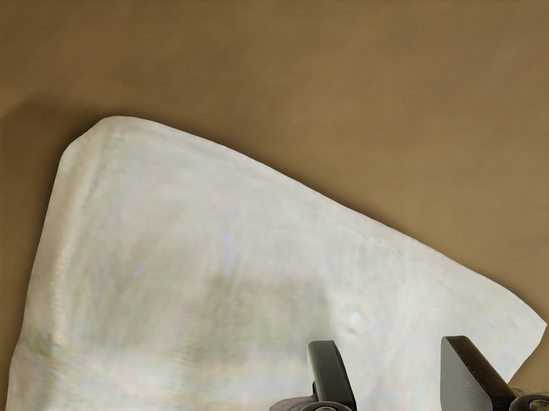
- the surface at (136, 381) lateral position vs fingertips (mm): left: 71
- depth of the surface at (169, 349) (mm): 181
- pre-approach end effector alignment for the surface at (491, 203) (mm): right: 43, up: 38
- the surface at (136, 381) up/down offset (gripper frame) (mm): down: 11
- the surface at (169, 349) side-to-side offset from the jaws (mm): left: 61
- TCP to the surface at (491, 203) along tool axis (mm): 44
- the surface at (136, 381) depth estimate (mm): 183
